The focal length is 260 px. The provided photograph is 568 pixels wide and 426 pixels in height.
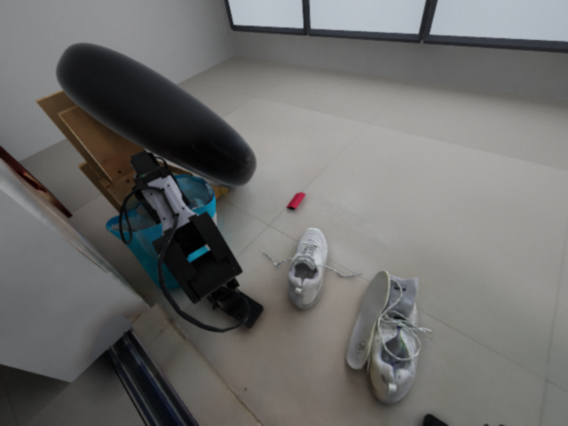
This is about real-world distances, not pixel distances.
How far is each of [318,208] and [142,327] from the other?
67.5 centimetres

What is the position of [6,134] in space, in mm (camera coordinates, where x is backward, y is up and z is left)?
(-1442, 438, 1545)

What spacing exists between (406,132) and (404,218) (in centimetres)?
55.1

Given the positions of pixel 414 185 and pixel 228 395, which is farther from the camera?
pixel 414 185

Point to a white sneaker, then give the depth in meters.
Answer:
(400, 352), 0.604 meters

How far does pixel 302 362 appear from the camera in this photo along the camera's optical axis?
636 millimetres

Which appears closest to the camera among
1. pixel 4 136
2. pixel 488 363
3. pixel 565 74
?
pixel 488 363

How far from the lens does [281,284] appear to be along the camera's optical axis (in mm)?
783

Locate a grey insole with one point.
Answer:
(367, 312)

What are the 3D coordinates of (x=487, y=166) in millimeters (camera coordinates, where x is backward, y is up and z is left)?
(-1010, 182, -795)

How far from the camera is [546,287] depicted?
2.239ft

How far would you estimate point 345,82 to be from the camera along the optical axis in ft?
5.558

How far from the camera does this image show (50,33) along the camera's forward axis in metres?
1.421

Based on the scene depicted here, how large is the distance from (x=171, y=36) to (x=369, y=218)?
199.7 centimetres

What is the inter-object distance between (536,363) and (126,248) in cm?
122.4

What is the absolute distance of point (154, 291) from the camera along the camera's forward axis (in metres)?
0.822

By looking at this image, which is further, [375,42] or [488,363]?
[375,42]

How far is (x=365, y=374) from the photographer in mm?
602

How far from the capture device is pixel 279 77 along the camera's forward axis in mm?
1889
